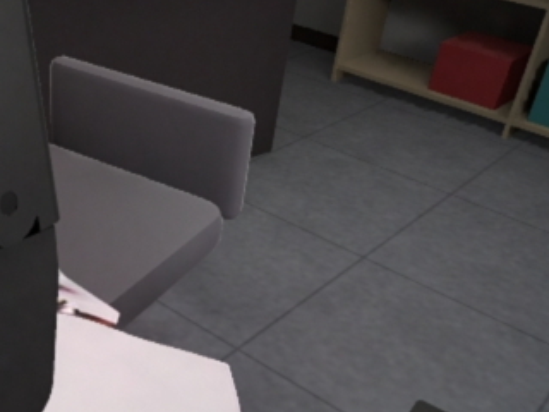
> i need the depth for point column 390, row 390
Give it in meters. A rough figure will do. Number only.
1.6
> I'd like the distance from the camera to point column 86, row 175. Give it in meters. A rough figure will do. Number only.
1.4
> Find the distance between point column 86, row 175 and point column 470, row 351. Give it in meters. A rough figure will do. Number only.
1.0
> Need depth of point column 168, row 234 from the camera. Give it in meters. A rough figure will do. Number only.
1.2
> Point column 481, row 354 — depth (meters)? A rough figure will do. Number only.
1.8
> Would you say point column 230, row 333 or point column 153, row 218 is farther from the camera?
point column 230, row 333
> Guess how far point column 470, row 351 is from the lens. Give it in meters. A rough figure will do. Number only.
1.8
